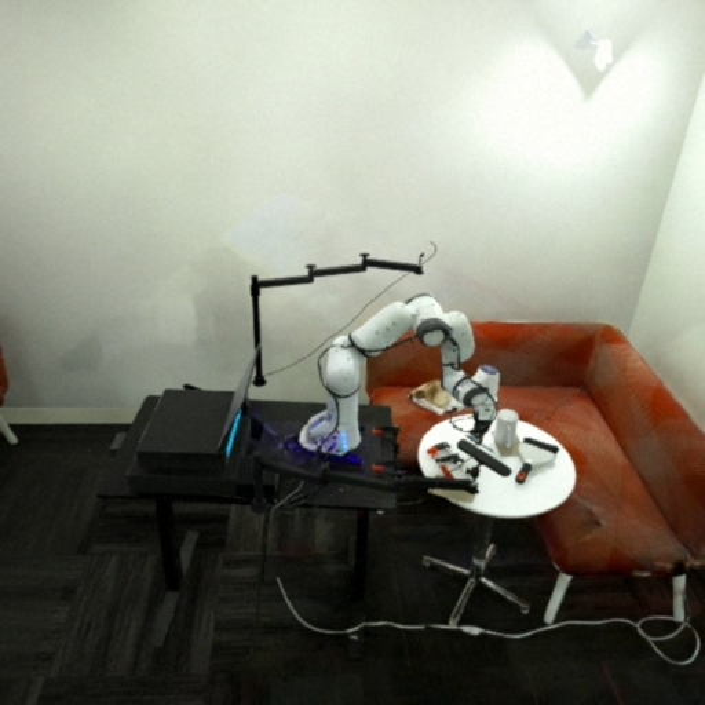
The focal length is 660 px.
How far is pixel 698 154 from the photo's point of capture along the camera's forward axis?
313.9 centimetres

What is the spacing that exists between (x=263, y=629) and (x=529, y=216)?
92.02 inches

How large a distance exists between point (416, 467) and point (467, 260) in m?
1.160

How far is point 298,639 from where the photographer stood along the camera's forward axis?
2.705 m

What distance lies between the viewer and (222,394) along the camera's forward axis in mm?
2481

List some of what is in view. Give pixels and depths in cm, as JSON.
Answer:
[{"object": "white brush", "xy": [529, 450], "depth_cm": 260.9}, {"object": "crumpled paper wrapper", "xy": [442, 400], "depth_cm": 340.5}, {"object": "dark grey box", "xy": [170, 427], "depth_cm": 229.6}, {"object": "white mug", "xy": [504, 428], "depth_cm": 264.3}, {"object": "bar clamp", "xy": [441, 460], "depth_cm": 257.2}]

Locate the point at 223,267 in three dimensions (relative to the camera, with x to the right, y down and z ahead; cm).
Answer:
(-66.8, -43.9, 344.6)

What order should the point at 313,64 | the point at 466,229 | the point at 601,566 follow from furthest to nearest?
the point at 466,229 → the point at 313,64 → the point at 601,566

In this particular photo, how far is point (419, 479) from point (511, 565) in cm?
139.5

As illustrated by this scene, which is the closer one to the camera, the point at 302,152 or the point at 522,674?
the point at 522,674

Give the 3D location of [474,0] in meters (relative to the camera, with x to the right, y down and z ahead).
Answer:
(0.531, -1.532, 2.892)

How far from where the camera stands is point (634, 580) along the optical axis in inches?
120.14

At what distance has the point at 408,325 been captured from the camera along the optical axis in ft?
7.162

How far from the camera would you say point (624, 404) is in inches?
123.67

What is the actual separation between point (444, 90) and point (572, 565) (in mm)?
2144

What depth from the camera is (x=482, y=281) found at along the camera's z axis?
3.580 metres

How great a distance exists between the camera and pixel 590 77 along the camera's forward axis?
3.084 m
